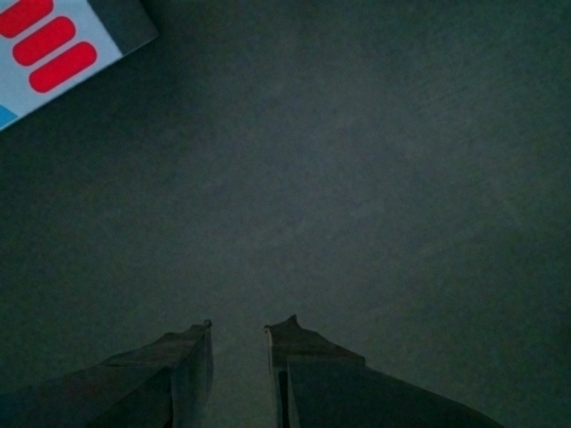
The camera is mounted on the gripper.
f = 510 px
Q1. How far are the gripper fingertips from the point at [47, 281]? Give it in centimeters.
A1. About 13.3 cm straight-line.

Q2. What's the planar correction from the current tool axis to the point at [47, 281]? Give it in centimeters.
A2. It's 8.9 cm to the left and 3.0 cm down in the gripper's frame.

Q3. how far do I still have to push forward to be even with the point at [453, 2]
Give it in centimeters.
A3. 6.3 cm or so.

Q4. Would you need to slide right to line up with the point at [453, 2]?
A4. yep

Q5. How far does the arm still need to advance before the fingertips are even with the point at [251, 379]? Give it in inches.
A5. Roughly 3.8 in.

